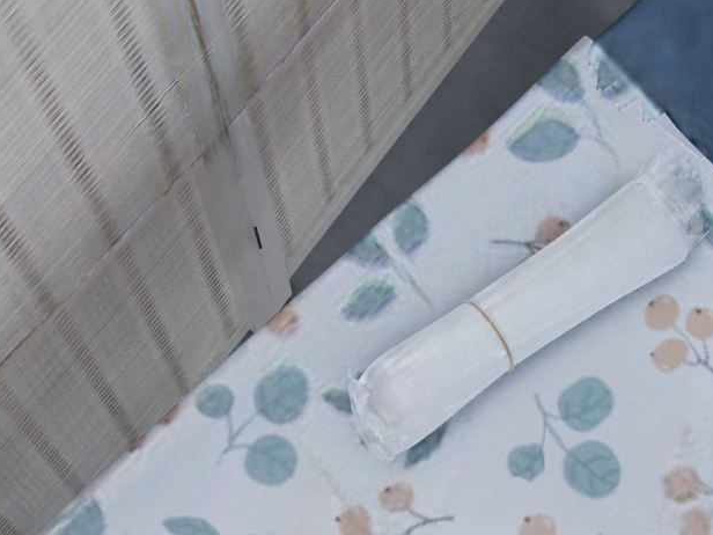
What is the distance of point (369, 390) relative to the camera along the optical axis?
4.037ft

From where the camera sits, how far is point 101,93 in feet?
4.371

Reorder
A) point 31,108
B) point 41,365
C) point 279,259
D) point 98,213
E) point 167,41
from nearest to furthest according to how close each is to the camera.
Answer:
point 31,108 < point 167,41 < point 98,213 < point 41,365 < point 279,259

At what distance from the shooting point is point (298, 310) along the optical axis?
4.240 ft

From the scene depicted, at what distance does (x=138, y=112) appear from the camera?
55.47 inches

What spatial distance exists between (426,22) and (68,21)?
0.757 meters

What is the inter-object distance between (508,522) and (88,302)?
17.69 inches

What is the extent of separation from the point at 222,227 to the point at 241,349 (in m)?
0.460

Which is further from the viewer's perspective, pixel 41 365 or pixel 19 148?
pixel 41 365

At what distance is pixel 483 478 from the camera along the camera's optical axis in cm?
125.8

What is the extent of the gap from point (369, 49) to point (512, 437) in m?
0.638

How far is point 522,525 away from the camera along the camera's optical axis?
124.9cm

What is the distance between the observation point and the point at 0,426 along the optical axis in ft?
5.175

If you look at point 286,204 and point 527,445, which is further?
point 286,204

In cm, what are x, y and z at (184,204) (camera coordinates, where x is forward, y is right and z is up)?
(161.5, -13.2, 4.8)

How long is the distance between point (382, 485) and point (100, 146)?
12.13 inches

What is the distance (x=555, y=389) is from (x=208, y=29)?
35.3 centimetres

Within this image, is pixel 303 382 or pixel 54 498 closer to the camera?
pixel 303 382

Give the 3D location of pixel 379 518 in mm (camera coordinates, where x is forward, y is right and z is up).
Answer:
(1253, 13, -149)

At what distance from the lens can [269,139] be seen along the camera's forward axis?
1720 mm

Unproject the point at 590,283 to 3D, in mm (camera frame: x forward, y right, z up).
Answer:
(1245, 139, -9)

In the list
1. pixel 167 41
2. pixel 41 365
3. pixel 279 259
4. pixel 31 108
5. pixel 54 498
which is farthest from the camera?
pixel 279 259

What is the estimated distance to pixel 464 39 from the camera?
206.9 cm
